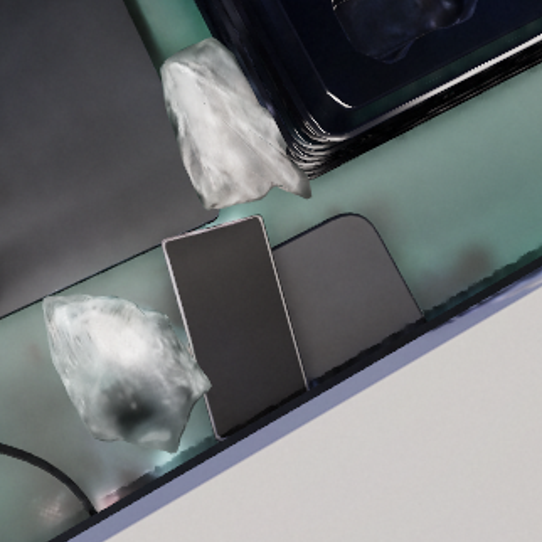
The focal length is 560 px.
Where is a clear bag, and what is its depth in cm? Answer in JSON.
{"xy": [103, 359], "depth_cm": 39.3}
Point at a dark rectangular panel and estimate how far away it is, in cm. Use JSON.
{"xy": [249, 332], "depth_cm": 43.1}
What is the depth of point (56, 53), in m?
0.43
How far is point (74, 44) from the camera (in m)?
0.43
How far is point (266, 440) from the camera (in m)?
0.35
